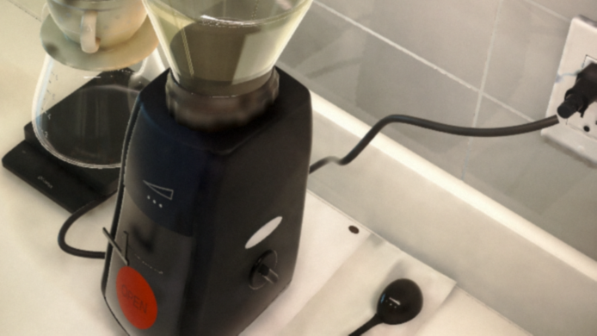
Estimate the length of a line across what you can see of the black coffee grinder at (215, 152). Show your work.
Physical size ≈ 14.9 cm
Endpoints: (124, 141), (309, 165)
Size in pixels = √((309 − 124)² + (165 − 141)²) = 187 px
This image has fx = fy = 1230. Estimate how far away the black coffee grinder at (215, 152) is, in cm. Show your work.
Distance = focal length × physical size / size in pixels = 1230 × 14.9 / 187 = 98.0 cm
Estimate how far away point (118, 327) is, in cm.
105.9
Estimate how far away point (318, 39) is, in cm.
109.9
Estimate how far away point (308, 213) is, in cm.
117.1
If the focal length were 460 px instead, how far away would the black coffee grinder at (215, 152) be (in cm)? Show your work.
Distance = focal length × physical size / size in pixels = 460 × 14.9 / 187 = 36.7 cm
